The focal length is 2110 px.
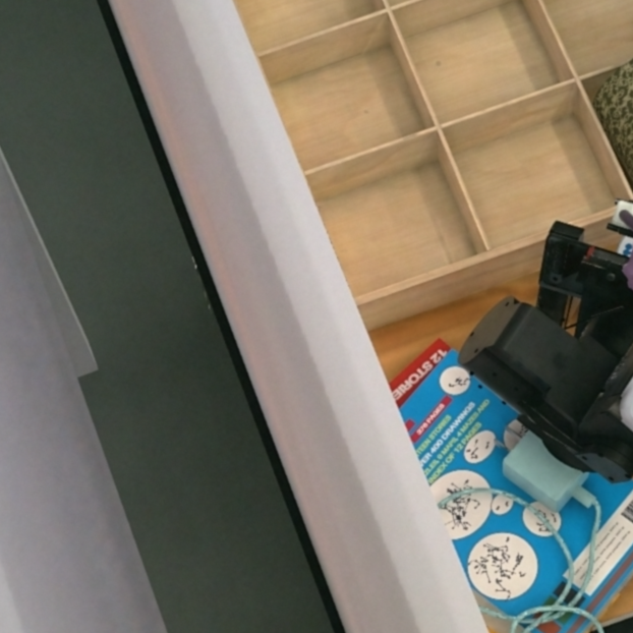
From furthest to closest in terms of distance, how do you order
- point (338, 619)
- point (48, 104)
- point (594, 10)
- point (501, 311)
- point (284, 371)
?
point (48, 104) > point (594, 10) > point (338, 619) > point (501, 311) > point (284, 371)

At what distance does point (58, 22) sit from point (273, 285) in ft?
5.80

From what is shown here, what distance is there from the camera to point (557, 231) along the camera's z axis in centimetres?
141.0

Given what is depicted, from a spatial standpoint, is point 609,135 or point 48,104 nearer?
point 609,135

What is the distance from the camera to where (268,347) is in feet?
3.70

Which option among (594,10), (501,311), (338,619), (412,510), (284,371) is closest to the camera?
(412,510)

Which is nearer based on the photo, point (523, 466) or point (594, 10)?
point (523, 466)

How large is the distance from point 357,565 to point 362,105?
677 mm

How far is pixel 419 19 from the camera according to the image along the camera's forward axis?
162.9 cm

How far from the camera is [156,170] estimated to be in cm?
249.0

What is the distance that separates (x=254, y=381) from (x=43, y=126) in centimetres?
106.4

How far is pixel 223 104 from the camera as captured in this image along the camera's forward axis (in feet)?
2.56

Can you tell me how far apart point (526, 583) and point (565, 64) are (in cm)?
40.5

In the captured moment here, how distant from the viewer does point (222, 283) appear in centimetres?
148.2

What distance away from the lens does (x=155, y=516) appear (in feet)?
7.59

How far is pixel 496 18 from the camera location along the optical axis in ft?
5.40

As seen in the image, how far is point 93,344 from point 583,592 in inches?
43.23

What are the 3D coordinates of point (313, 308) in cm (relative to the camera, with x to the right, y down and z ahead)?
(-0.1, -0.2, 69.3)

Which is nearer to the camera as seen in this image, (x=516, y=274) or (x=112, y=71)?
(x=516, y=274)

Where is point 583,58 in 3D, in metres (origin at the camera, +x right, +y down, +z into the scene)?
(0.205, -0.198, 1.626)

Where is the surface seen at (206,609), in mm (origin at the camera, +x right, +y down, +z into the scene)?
(-119, 316, 2265)

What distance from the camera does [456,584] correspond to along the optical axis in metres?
0.54

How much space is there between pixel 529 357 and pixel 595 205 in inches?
11.64
